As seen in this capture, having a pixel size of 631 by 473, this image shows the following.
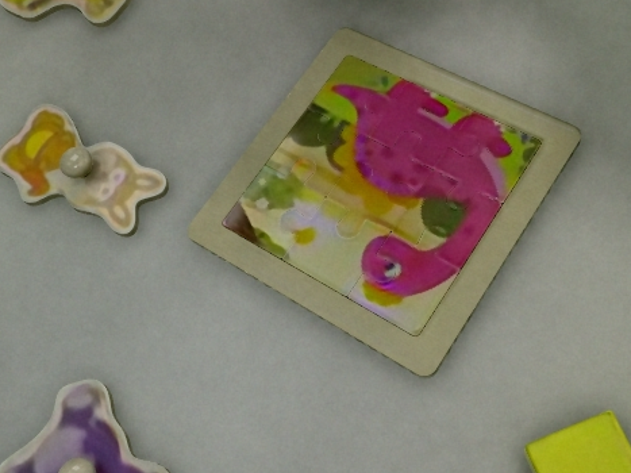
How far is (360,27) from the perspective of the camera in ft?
1.162

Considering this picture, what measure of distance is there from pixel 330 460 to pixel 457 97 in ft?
0.474

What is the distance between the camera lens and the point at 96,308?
32.4cm

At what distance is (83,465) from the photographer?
28.5 cm

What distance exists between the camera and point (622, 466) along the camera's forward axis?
0.815ft

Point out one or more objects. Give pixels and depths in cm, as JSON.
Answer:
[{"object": "wooden dinosaur puzzle board", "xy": [247, 254], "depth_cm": 31.5}]

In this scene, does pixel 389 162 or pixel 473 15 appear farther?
pixel 473 15

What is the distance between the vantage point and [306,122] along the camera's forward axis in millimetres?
335

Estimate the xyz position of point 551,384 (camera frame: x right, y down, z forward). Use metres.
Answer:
(0.078, 0.049, 0.276)

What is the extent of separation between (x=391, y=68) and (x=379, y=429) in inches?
5.64

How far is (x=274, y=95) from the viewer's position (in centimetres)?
34.9

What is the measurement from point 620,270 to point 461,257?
0.055 metres

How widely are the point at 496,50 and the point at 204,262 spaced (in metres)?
0.143

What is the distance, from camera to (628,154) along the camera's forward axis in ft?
1.000

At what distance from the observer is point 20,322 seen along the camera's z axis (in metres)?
0.329

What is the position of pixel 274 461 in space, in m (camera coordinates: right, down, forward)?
(-0.014, 0.076, 0.285)

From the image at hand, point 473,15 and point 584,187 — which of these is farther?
point 473,15

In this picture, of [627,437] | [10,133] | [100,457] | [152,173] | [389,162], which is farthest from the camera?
[10,133]
